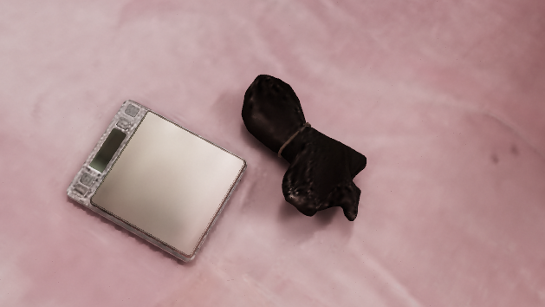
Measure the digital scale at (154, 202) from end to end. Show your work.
True size: about 12.7 cm
Endpoints: (96, 144), (219, 213)
Size in the image = sqrt((219 - 96)^2 + (213 - 144)^2) = 141 px
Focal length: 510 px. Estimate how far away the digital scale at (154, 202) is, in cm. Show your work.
Distance from the camera = focal length * true size / size in the image = 510 * 12.7 / 141 = 45.9 cm
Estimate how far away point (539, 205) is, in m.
0.450
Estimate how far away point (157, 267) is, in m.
0.438
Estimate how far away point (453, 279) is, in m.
0.436
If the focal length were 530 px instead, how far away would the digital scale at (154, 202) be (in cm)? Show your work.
Distance from the camera = focal length * true size / size in the image = 530 * 12.7 / 141 = 47.7 cm
